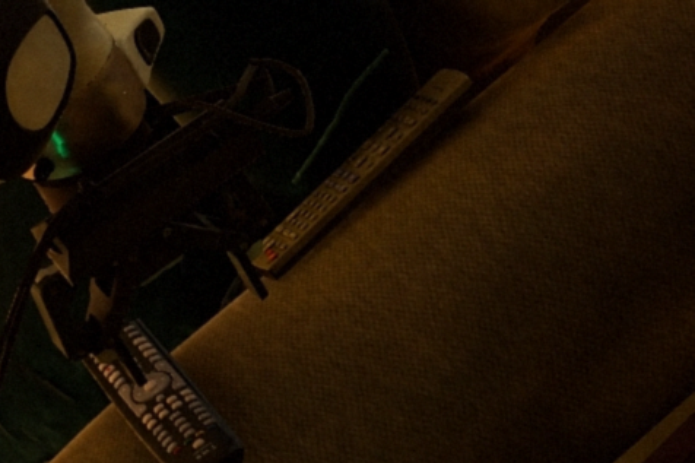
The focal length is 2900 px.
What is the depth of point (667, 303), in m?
1.857
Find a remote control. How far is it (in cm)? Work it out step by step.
Location: (272, 262)
Edges: (260, 273), (465, 75)
Size in the image = sqrt((465 - 260)^2 + (273 - 75)^2) = 285 px
Real size ≈ 19.3 cm
Distance = focal length * real size / size in the image = 2900 * 19.3 / 285 = 196.4 cm
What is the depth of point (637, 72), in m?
1.919
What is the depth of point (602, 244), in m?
1.857
